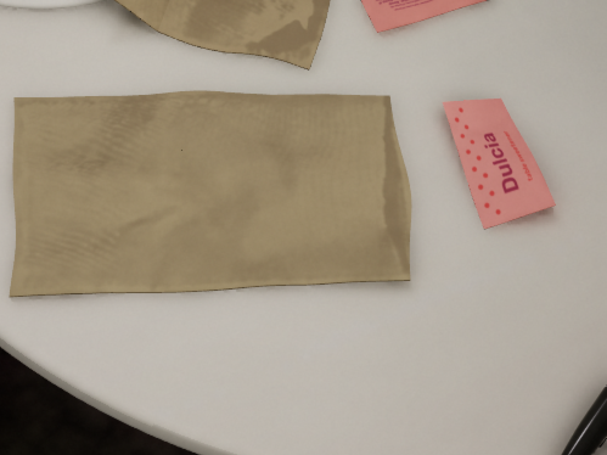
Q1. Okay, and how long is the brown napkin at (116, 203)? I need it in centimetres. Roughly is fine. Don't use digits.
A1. Seventeen centimetres.

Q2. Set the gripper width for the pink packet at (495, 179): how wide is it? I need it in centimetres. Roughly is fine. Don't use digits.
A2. Three centimetres.

